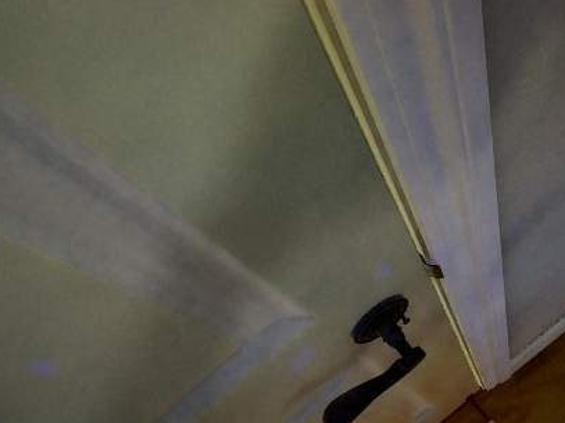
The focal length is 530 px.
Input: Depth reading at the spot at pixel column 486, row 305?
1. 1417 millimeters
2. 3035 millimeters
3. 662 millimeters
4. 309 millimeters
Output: 3. 662 millimeters
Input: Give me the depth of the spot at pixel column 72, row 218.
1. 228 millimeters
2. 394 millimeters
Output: 1. 228 millimeters
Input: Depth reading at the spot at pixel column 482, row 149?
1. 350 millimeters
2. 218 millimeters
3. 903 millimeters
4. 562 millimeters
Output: 1. 350 millimeters
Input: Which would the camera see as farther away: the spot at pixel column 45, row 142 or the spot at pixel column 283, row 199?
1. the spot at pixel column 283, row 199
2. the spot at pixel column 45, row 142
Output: 1. the spot at pixel column 283, row 199
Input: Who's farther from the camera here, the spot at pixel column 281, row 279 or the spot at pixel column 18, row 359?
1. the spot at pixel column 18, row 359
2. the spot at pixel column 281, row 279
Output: 2. the spot at pixel column 281, row 279
